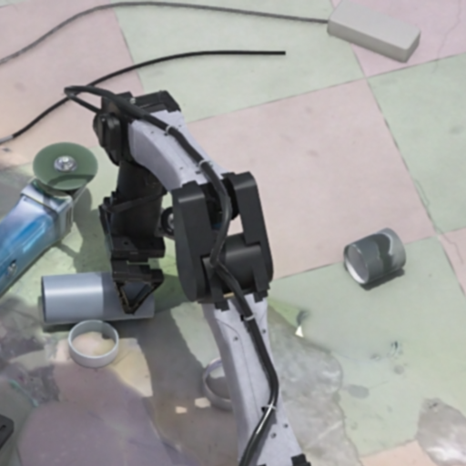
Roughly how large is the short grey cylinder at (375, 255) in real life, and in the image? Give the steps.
Actual size ≈ 7.8 cm
Edge pixels: (347, 268), (402, 243)
Size in the image = √((402 − 347)² + (268 − 243)²) = 60 px
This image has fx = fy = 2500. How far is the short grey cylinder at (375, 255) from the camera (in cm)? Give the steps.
Distance from the camera = focal length × actual size / size in the image = 2500 × 7.8 / 60 = 325.0 cm
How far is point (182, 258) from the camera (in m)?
2.716
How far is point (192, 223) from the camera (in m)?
2.681
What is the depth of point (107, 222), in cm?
298.8
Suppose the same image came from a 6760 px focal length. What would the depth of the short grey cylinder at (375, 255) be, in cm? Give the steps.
Distance from the camera = focal length × actual size / size in the image = 6760 × 7.8 / 60 = 878.8 cm
